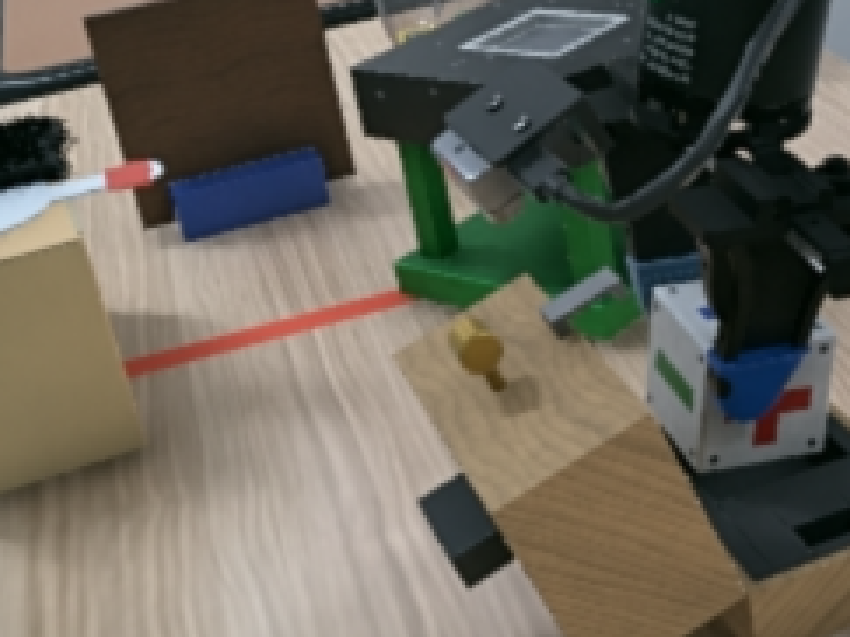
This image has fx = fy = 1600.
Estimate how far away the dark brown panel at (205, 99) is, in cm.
87.1
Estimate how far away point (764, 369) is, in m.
0.505
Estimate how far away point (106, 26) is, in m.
0.854
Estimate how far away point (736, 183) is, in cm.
46.4
